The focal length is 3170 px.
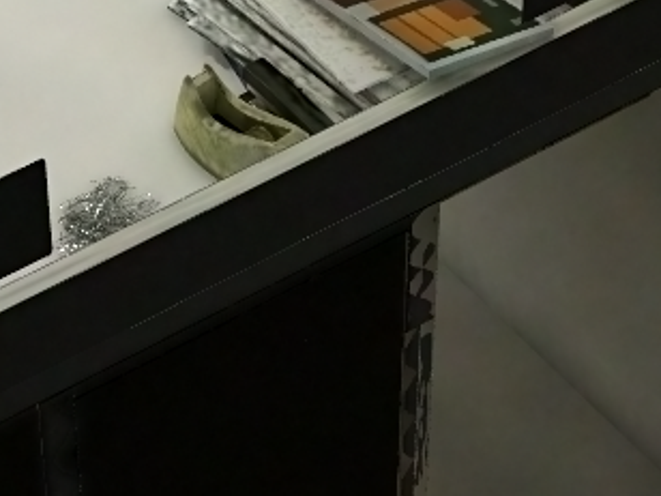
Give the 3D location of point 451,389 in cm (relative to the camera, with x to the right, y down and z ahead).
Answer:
(14.8, 17.3, 386.9)

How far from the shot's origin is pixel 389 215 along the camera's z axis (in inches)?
121.12

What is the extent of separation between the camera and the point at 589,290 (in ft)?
12.271

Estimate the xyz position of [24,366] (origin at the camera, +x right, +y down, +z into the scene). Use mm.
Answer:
(-278, 107, 2871)

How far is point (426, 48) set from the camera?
3.042 m

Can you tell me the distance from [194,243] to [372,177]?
0.677 feet

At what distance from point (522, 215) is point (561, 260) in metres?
0.076

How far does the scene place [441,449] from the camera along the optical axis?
3.800 m

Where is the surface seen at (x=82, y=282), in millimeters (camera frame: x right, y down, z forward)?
(-223, 31, 2851)

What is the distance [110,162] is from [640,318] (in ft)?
2.720

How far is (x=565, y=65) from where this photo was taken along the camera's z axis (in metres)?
3.106

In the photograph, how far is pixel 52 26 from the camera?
323.2 cm

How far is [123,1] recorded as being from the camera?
10.699ft

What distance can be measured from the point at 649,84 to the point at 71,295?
693 mm

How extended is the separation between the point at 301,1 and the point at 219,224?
0.306m

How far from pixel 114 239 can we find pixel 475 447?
103.1cm

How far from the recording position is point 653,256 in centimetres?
358.6

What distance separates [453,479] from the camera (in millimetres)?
3766
